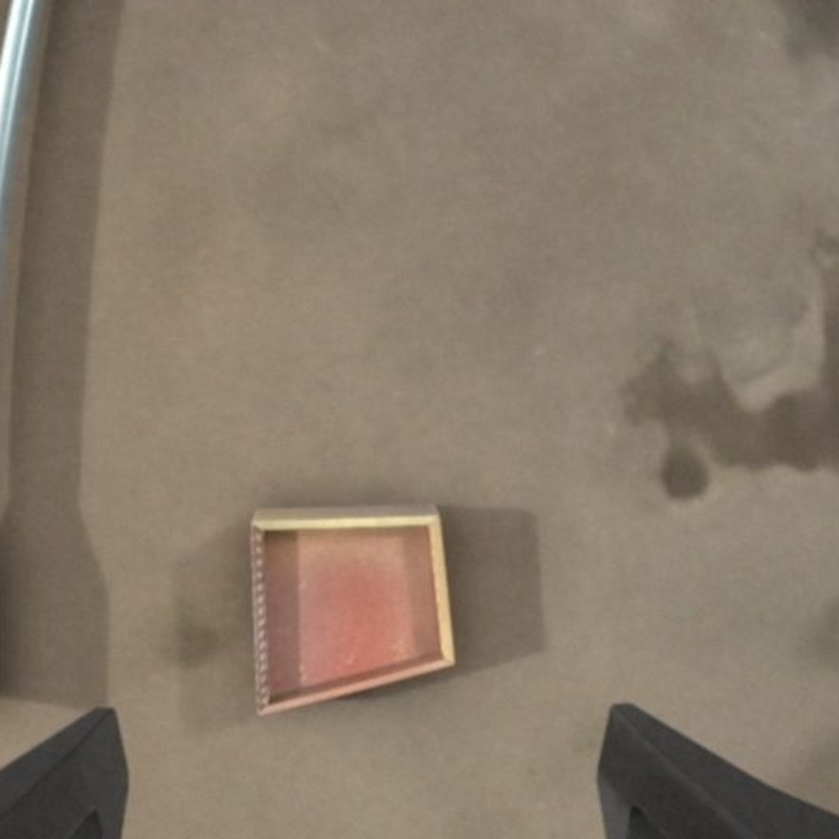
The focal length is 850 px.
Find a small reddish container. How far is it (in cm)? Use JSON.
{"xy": [340, 620], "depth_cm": 17.6}
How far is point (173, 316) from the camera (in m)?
0.176
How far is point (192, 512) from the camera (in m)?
0.181
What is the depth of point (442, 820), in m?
0.190
